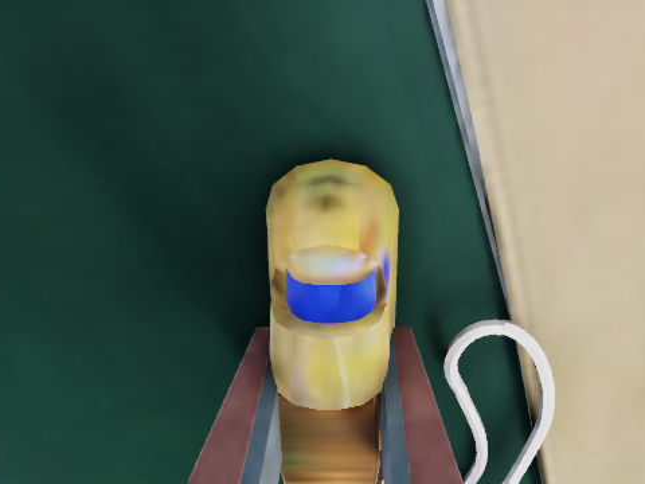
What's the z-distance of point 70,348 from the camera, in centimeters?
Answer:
Approximately 18.2 centimeters
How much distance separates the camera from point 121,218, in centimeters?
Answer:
Approximately 16.1 centimeters
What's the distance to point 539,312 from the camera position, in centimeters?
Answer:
Approximately 15.8 centimeters
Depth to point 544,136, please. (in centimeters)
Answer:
Approximately 13.5 centimeters
